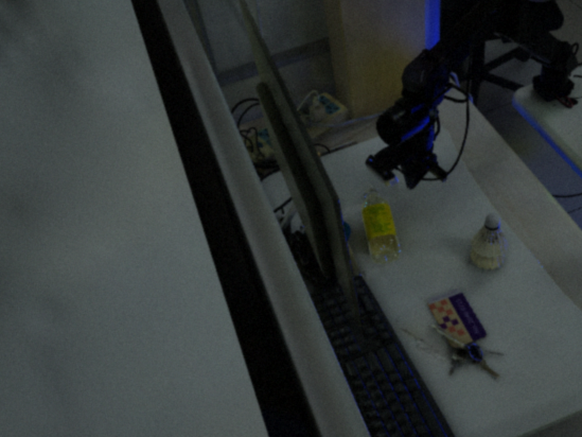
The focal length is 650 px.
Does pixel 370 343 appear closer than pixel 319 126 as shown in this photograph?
Yes

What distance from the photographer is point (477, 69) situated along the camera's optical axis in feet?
8.37

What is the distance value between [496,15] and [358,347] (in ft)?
2.07

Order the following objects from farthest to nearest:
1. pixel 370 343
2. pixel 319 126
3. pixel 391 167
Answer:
pixel 319 126, pixel 391 167, pixel 370 343

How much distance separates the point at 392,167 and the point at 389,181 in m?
0.03

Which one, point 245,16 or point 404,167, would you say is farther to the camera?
point 404,167

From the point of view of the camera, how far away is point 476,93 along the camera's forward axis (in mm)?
2521

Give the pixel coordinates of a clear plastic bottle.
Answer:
(388, 249)

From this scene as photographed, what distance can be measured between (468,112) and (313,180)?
1.079 ft

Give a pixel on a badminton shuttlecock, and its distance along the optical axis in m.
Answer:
(499, 247), 1.137 m

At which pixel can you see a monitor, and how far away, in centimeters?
(303, 158), 98.7 centimeters

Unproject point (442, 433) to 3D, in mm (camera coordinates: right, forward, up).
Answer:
(230, 972, -325)

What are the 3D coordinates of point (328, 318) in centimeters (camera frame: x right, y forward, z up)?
(6.5, 112.8, -17.5)

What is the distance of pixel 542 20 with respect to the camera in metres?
2.16

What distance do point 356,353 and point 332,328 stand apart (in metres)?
0.07

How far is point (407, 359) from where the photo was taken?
1062 mm

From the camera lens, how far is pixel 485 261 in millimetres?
1163

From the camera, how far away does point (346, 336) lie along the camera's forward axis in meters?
1.10

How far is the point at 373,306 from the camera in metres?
1.13

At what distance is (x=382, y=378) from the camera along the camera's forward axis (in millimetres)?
1042

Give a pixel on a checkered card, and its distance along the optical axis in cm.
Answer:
(461, 316), 111.3 cm
